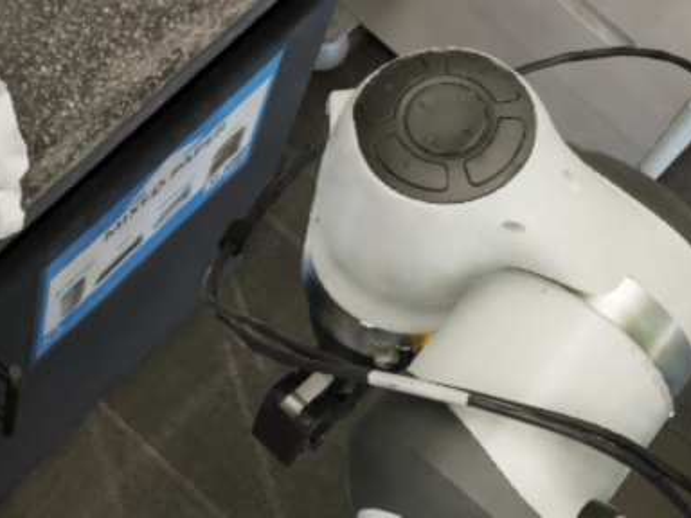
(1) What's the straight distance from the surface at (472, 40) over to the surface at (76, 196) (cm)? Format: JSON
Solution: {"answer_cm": 82}
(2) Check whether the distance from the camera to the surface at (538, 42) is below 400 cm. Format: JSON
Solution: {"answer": true}
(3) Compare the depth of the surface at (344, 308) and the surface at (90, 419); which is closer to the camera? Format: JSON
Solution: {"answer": "surface at (344, 308)"}
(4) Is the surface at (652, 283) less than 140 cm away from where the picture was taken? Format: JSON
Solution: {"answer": true}
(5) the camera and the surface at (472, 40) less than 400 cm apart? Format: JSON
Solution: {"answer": true}
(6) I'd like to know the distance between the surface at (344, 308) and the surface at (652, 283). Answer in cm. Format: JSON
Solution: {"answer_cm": 15}
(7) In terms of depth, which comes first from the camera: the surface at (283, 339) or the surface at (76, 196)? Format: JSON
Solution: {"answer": "surface at (283, 339)"}
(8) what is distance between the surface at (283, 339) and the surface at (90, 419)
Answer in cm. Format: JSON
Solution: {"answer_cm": 137}
